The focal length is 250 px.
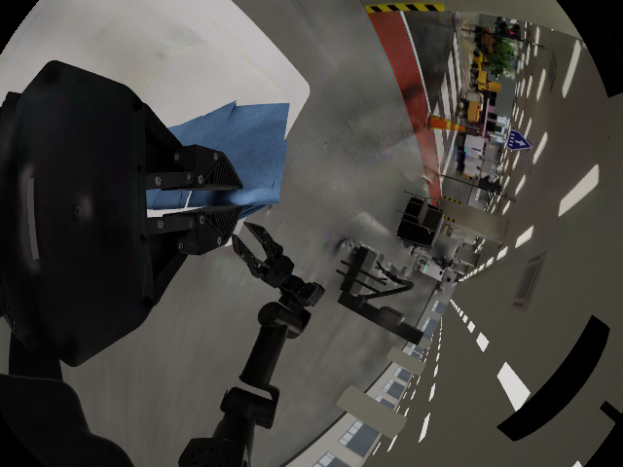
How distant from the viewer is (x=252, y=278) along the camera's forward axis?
2.000m

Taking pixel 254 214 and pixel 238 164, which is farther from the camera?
pixel 254 214

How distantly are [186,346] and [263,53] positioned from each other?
197.2 cm

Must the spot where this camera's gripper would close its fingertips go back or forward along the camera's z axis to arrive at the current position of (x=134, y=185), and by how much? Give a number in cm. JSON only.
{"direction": "back", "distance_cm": 12.8}

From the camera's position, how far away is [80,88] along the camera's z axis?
0.036m

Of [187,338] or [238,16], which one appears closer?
[238,16]

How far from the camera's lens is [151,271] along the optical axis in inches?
2.88

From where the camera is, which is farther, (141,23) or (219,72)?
(219,72)

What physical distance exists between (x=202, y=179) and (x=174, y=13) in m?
0.554

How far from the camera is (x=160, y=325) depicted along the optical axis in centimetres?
140.3

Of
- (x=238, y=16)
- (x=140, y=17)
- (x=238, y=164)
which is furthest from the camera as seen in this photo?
(x=238, y=16)

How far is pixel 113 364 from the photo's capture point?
3.737 feet

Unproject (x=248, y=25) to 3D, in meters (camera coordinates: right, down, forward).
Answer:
(-0.166, -0.550, 0.478)

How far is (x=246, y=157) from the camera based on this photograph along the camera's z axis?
232 mm

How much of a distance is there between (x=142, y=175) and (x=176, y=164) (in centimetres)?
4.4

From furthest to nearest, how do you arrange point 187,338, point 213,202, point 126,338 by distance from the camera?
point 187,338
point 126,338
point 213,202

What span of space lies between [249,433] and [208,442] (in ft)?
0.513

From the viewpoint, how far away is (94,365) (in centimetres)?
101.9

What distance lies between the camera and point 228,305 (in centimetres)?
187.9

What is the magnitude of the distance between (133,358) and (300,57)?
247.6cm

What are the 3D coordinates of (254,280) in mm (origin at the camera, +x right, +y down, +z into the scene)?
(-481, 399, 2027)

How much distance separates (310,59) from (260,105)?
5.706 feet

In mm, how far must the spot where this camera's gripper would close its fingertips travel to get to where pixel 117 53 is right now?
474

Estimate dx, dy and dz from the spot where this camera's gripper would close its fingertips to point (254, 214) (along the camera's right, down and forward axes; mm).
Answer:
(-349, -109, 1579)

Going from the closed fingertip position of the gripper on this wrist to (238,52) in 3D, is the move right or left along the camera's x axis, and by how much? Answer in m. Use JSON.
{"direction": "left", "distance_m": 0.122}

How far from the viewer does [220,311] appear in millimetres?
1830

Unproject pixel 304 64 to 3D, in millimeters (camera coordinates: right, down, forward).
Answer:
(-54, -1260, 1549)
